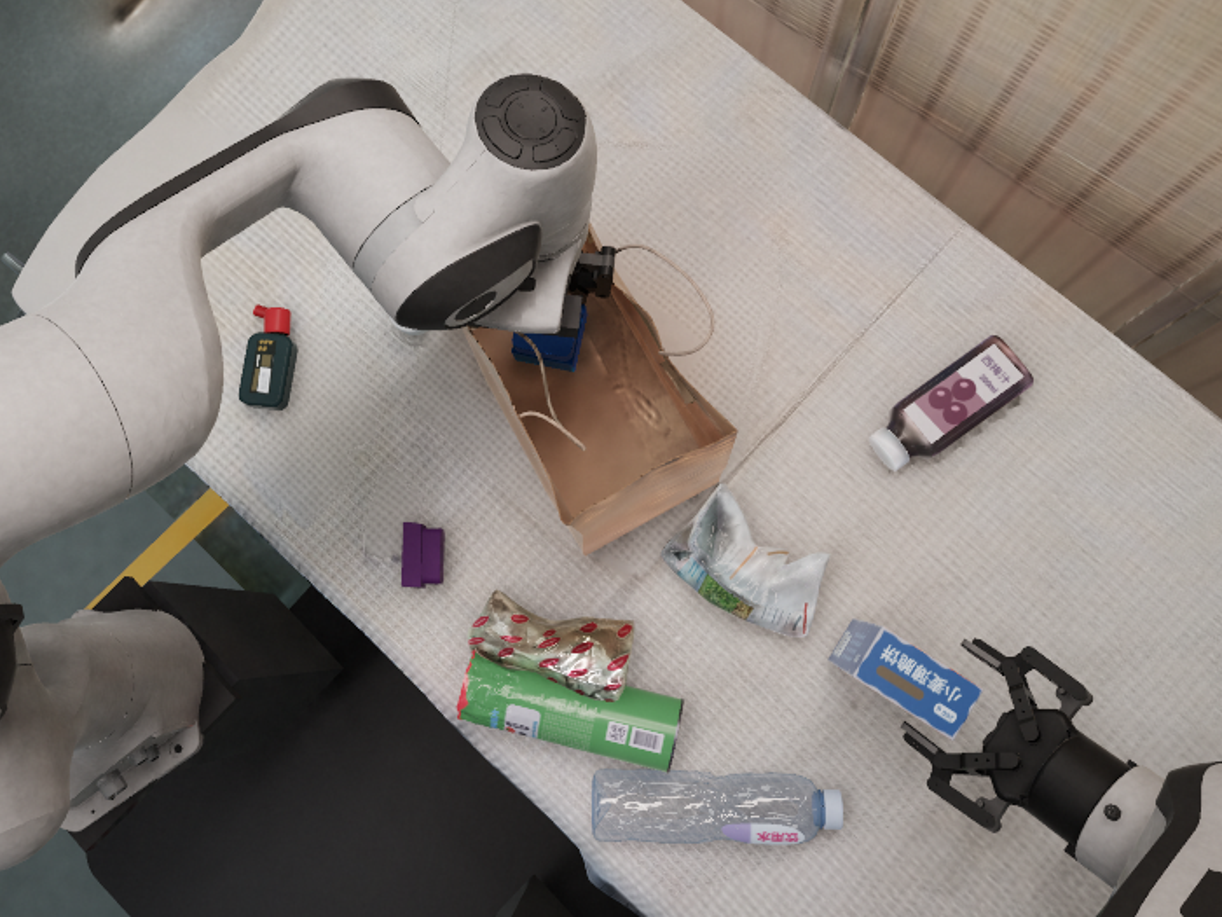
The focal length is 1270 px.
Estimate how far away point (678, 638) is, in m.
1.25
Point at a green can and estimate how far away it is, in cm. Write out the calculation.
Pixel: (634, 725)
Endpoints: (462, 683), (677, 736)
Size in the image = √((677 - 462)² + (736 - 683)²) = 221 px
Actual size ≈ 20.3 cm
Depth = focal length · actual size / size in the image = 1270 · 20.3 / 221 = 116.7 cm
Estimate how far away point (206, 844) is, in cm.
179.6
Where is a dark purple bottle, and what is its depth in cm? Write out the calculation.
Pixel: (943, 413)
Endpoints: (899, 441), (1017, 356)
Size in the image = √((1017 - 899)² + (441 - 356)²) = 145 px
Actual size ≈ 14.1 cm
Depth = focal length · actual size / size in the image = 1270 · 14.1 / 145 = 123.5 cm
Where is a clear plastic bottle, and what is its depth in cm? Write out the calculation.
Pixel: (648, 802)
Endpoints: (592, 804), (825, 810)
Size in the image = √((825 - 592)² + (810 - 804)²) = 233 px
Actual size ≈ 21.1 cm
Depth = focal length · actual size / size in the image = 1270 · 21.1 / 233 = 115.0 cm
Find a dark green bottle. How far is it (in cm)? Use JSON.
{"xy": [276, 371], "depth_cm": 130.8}
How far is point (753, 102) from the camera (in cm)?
135.4
